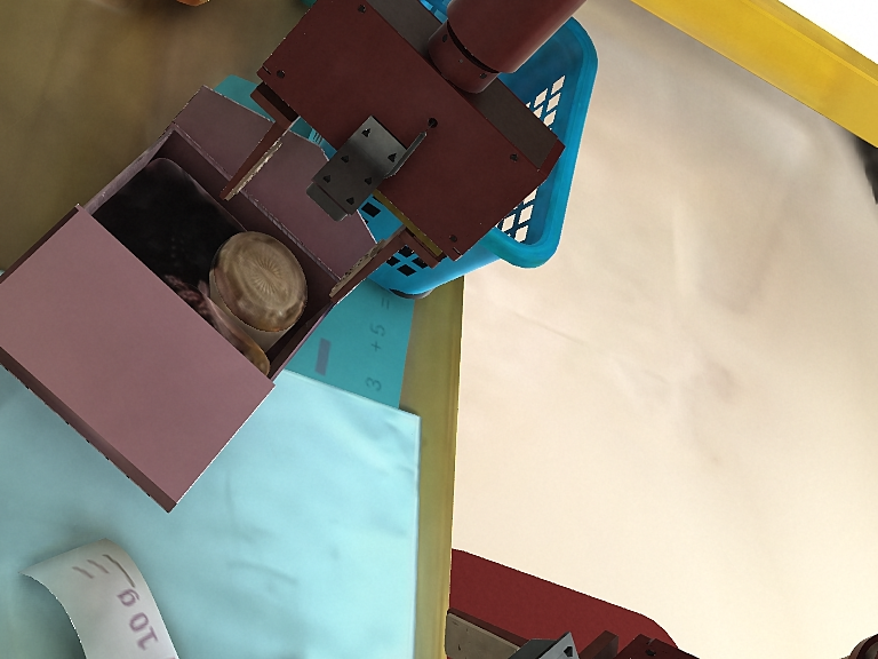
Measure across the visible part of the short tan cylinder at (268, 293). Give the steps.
Real size ≈ 6.2 cm
Edges: (221, 246), (296, 321)
Apparent size = √((296 − 221)² + (321 − 246)²) = 106 px
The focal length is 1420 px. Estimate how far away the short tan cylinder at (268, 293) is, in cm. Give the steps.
Depth = focal length × real size / apparent size = 1420 × 6.2 / 106 = 83.1 cm
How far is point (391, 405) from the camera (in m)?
0.922
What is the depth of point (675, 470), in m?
2.188
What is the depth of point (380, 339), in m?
0.942
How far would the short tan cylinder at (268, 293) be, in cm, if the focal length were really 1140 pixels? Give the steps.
Depth = focal length × real size / apparent size = 1140 × 6.2 / 106 = 66.7 cm
